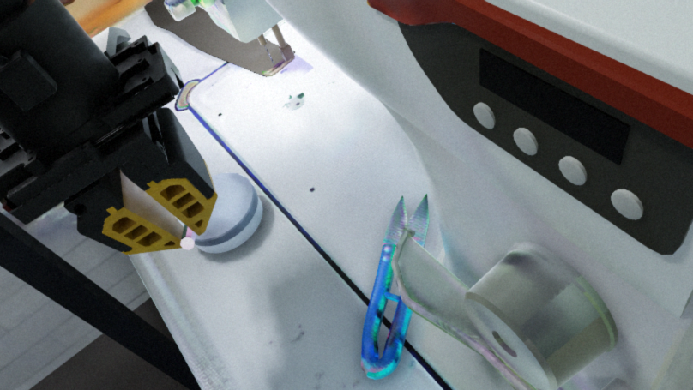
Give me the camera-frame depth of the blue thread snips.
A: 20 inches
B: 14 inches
B
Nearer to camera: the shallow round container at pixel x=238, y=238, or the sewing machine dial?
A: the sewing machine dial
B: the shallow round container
A
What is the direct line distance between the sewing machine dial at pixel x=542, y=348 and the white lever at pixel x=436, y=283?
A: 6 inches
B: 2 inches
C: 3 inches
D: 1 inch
C
